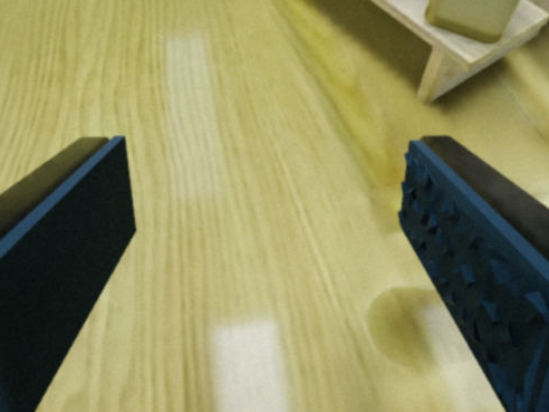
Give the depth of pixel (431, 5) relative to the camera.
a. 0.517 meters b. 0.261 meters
b.
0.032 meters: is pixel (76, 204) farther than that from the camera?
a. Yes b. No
a.
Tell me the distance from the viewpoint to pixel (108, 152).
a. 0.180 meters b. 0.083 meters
b.
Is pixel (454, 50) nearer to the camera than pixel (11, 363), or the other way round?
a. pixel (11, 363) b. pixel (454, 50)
a.
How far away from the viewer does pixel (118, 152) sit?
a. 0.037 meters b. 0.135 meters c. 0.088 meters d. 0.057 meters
c.
